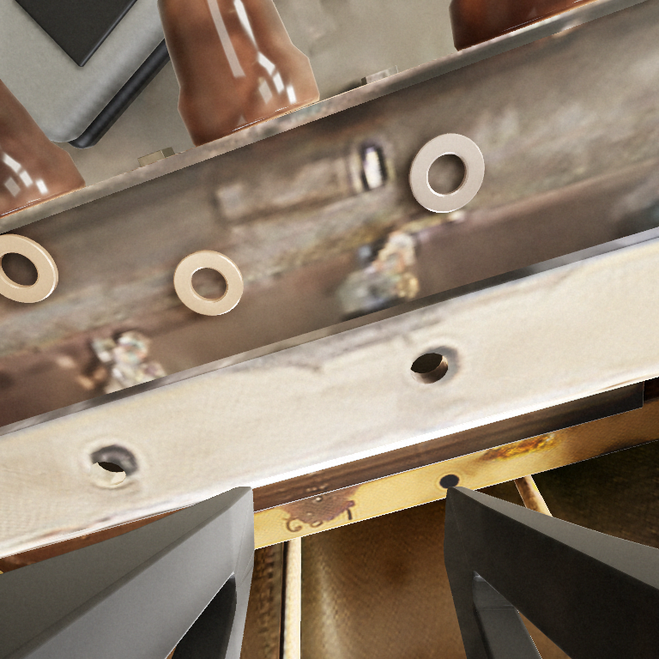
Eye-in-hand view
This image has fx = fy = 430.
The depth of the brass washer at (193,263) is 14 centimetres.
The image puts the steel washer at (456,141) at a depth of 13 centimetres.
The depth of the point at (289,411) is 11 centimetres.
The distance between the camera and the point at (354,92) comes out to 12 centimetres.
